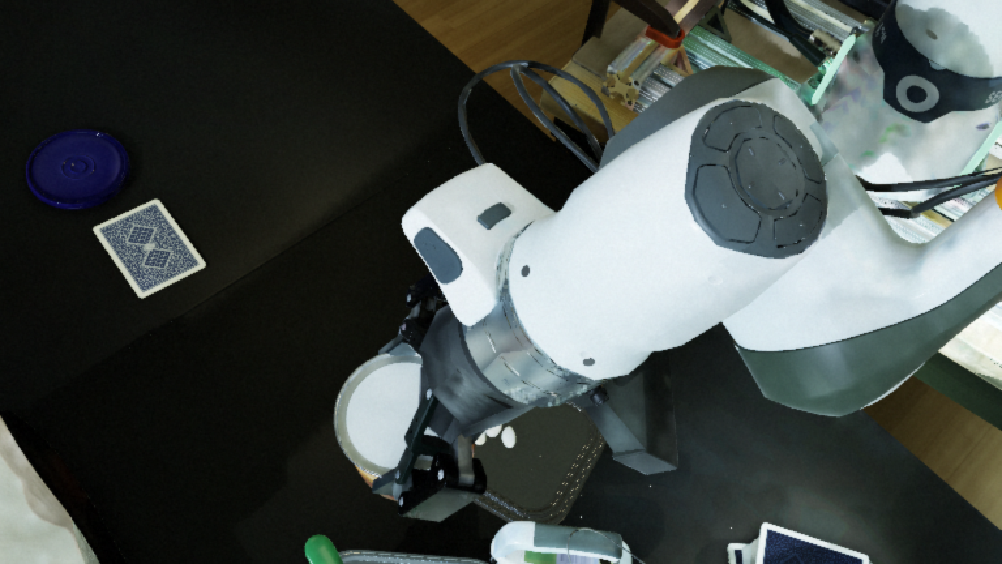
Seen from the camera, of the small sealed tin and the blue round lid seen at (x=71, y=159) the further one is the blue round lid.
The span of the single playing card seen at (x=157, y=261) from edge to edge is 6.4 centimetres.
Looking through the camera, the single playing card seen at (x=157, y=261) is about 90.2 centimetres away.
The estimated width of the blue round lid seen at (x=71, y=159) is 8.9 centimetres.
